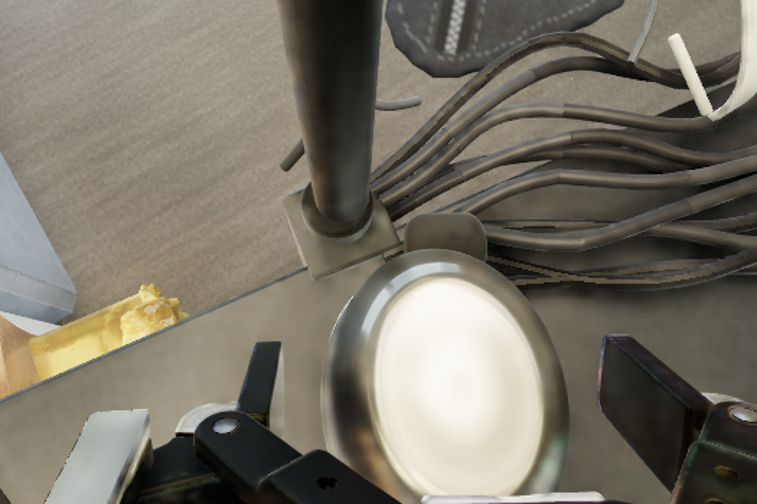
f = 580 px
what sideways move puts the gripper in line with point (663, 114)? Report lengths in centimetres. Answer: 10.1 centimetres right or so.
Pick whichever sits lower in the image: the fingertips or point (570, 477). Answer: Point (570, 477) is lower in the image.
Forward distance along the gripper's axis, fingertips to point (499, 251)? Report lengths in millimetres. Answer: Around 45 millimetres forward.
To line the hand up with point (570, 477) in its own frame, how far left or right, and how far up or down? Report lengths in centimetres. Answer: Shift 4.7 centimetres right and 4.8 centimetres down.
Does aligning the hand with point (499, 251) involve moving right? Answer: Yep.
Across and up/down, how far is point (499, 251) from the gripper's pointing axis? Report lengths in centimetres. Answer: Go 3.1 centimetres right and 1.7 centimetres up.
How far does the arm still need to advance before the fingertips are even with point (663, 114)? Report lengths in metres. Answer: Estimated 0.071 metres.
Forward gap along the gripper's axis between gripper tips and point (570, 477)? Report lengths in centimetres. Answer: Estimated 0.6 centimetres.
